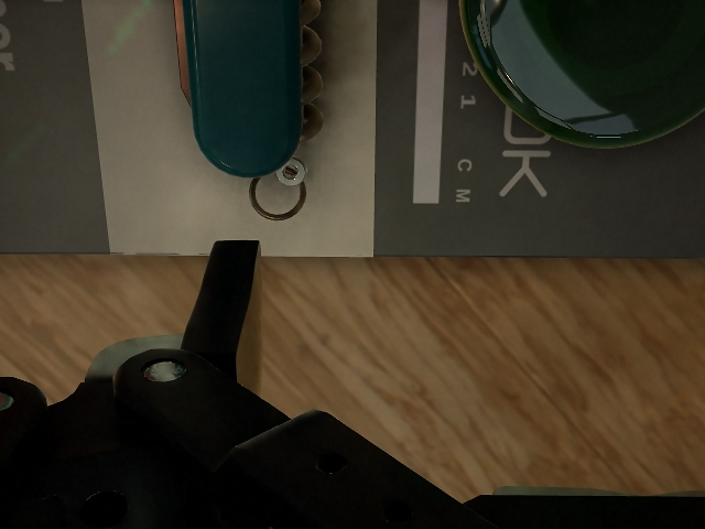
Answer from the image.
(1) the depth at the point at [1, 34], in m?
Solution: 0.186
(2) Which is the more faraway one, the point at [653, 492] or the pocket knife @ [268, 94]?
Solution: point at [653, 492]
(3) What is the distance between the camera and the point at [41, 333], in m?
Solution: 0.222
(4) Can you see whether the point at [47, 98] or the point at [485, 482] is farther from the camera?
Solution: point at [485, 482]
